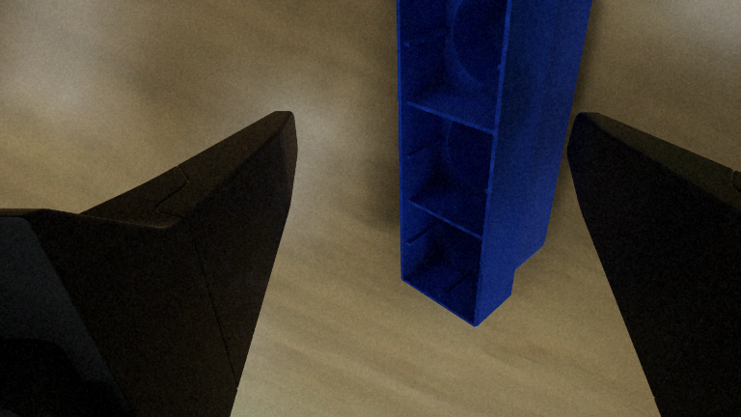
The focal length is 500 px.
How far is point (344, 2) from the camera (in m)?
0.143
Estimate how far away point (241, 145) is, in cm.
8.7
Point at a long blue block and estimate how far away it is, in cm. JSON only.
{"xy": [476, 88], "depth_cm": 13.3}
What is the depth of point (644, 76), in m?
0.143
